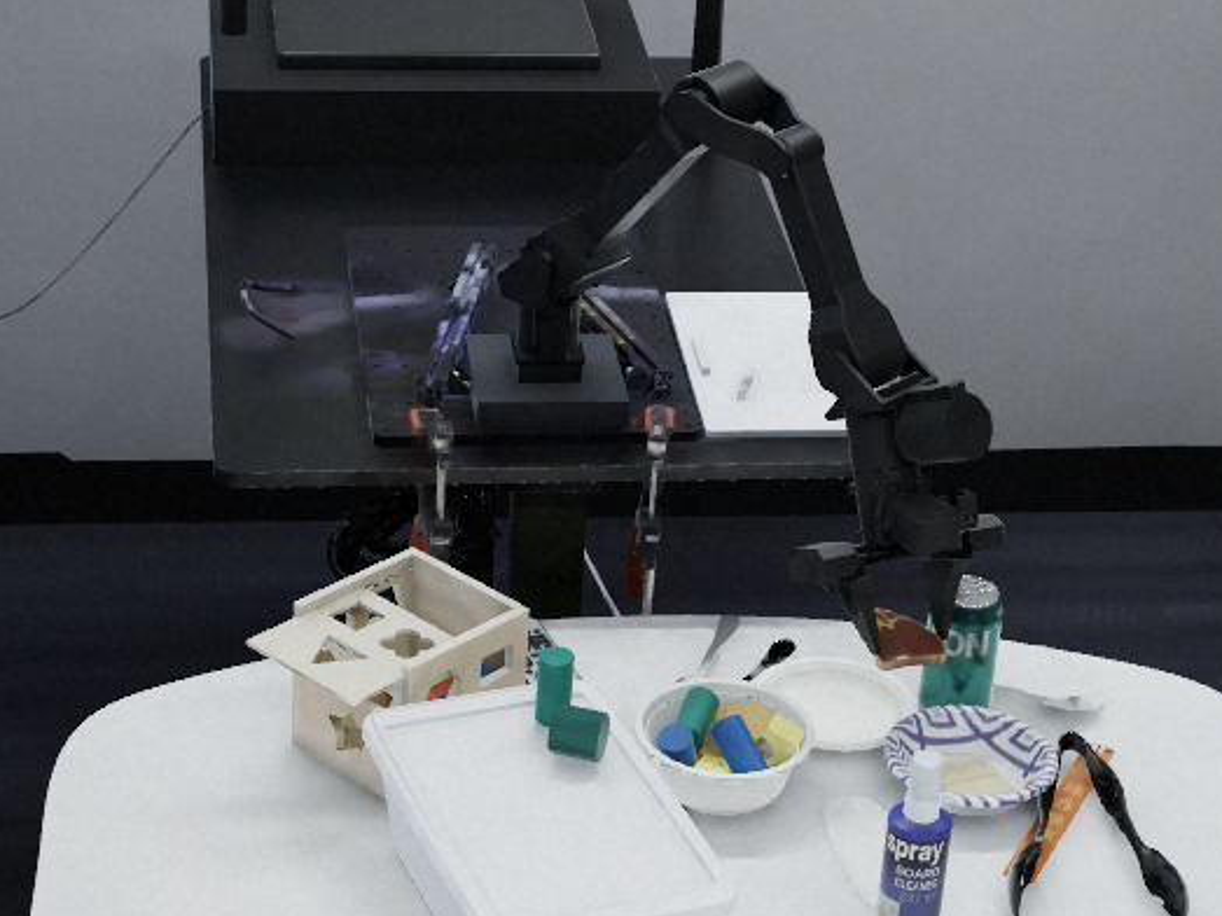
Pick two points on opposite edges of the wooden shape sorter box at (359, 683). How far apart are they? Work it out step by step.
Physical size ~ 21.0 cm
Edges: (292, 738), (481, 584)
Size in pixels = sqrt((481 - 292)**2 + (738 - 584)**2) = 244 px
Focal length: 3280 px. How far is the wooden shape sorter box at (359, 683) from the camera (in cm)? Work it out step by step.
Distance from the camera = focal length * physical size / size in pixels = 3280 * 21.0 / 244 = 282.3 cm
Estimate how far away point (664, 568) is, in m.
4.60
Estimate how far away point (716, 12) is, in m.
3.69
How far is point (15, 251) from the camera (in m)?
4.37
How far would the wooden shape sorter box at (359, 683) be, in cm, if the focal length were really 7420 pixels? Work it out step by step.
Distance from the camera = focal length * physical size / size in pixels = 7420 * 21.0 / 244 = 638.6 cm
